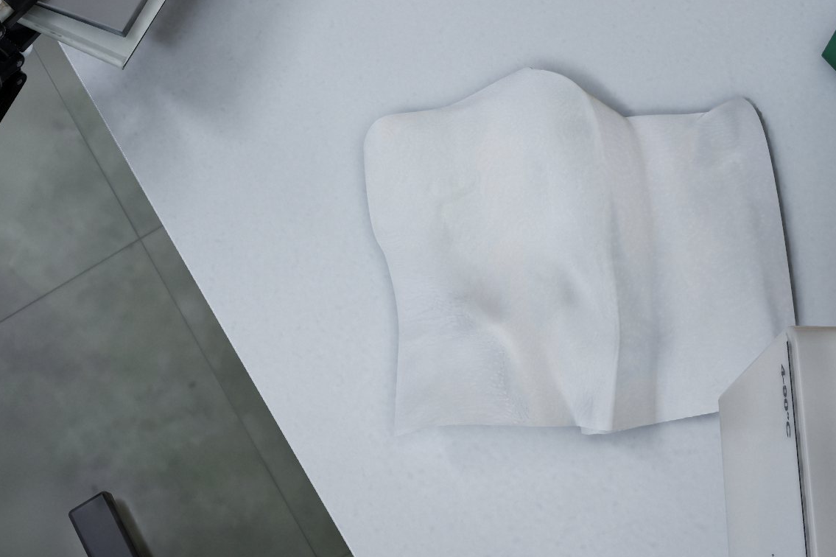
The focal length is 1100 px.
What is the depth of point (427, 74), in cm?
82.2
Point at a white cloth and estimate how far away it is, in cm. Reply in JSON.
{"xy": [571, 267], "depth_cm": 75.1}
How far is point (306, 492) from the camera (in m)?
1.581
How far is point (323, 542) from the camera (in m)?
1.556
